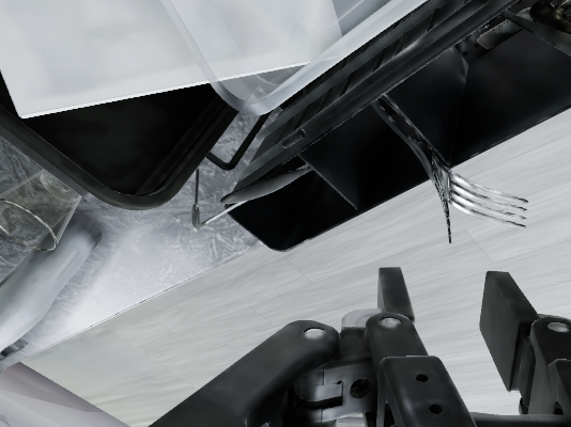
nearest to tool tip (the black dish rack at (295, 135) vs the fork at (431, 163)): the fork
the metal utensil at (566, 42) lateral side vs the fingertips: right
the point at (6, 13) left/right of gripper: left
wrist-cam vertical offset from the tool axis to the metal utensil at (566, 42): up: 3 inches
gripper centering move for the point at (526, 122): right: 2 inches; up: 2 inches
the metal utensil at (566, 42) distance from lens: 8 inches
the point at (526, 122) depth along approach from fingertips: 5 inches
